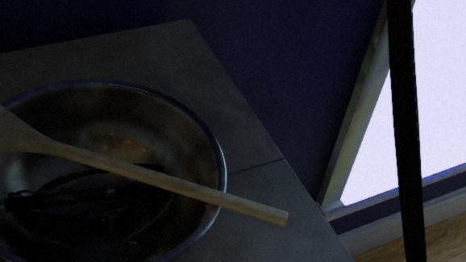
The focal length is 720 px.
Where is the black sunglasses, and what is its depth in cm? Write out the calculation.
Pixel: (83, 231)
Endpoints: (29, 232), (165, 210)
Apparent size = √((165 − 29)² + (232 − 210)²) = 138 px
Physical size ≈ 10.6 cm
Distance = focal length × physical size ÷ apparent size = 720 × 10.6 ÷ 138 = 55.3 cm
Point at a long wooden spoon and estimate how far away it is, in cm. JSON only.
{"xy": [27, 139], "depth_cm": 52.9}
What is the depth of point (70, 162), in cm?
61.4
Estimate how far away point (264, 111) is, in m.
1.043
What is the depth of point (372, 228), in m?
1.509
